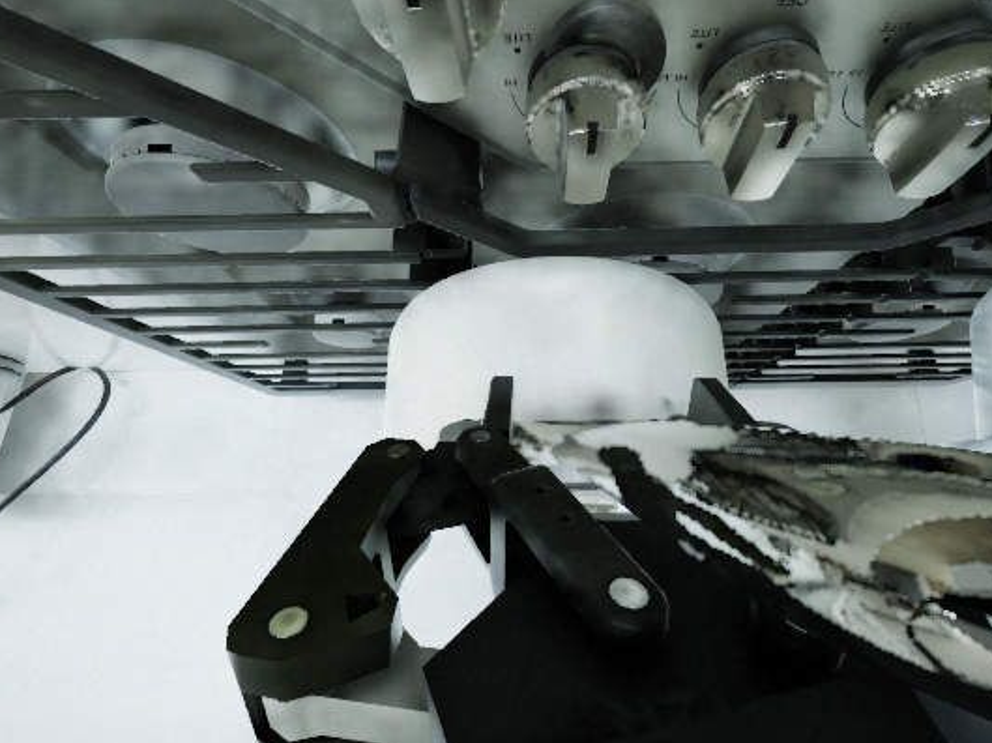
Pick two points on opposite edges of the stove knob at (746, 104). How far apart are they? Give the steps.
Physical span ~ 3.8 cm
Edge pixels: (713, 80), (804, 147)
Span in pixels = sqrt((804 - 713)**2 + (147 - 80)**2) = 113 px
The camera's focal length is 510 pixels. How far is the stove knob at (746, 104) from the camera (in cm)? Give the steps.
Depth = focal length * physical span / span in pixels = 510 * 3.8 / 113 = 17.2 cm
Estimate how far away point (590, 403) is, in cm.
21.0
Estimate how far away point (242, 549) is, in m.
0.622
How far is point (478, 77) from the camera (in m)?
0.185
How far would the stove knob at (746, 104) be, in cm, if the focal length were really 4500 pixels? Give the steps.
Depth = focal length * physical span / span in pixels = 4500 * 3.8 / 113 = 151.3 cm
